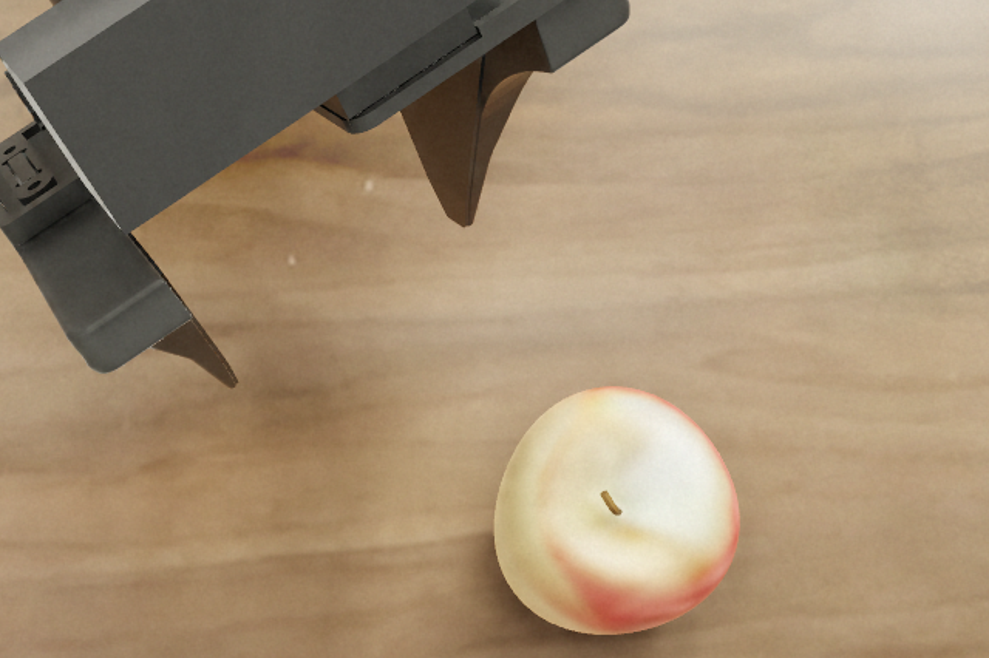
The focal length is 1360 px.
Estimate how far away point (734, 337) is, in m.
0.417
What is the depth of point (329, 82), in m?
0.193
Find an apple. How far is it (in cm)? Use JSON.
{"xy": [655, 504], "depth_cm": 34.7}
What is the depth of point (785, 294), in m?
0.419
